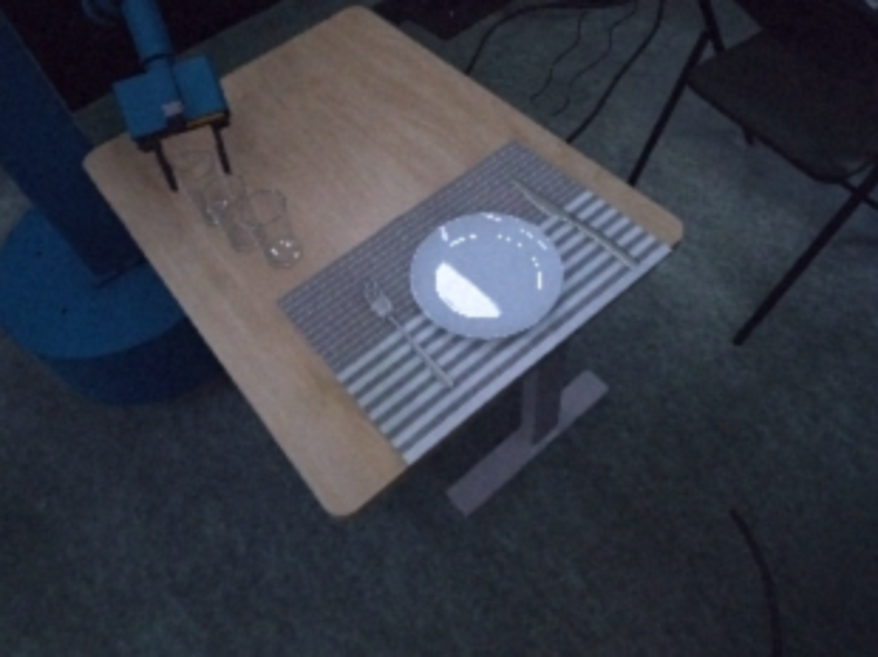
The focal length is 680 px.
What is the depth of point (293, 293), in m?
0.956
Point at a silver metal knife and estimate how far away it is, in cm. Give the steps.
Position in the image: (579, 225)
Edges: (515, 185), (639, 265)
Size in the image = sqrt((639 - 515)^2 + (265 - 185)^2) = 148 px
True size: about 21.6 cm
Depth = focal length * true size / size in the image = 680 * 21.6 / 148 = 99.2 cm
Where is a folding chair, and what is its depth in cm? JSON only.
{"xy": [870, 92], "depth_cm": 127.5}
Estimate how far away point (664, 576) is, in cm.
122.7
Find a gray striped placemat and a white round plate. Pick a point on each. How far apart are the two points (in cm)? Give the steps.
Gray striped placemat: pixel (361, 346), depth: about 89.2 cm
White round plate: pixel (474, 281), depth: about 92.0 cm
Offset across the image: about 17.2 cm
Depth offset = 92.0 - 89.2 = 2.8 cm
Distance = sqrt(offset across the image^2 + depth offset^2) = sqrt(17.2^2 + 2.8^2) = 17.4 cm
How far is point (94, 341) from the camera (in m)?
1.347
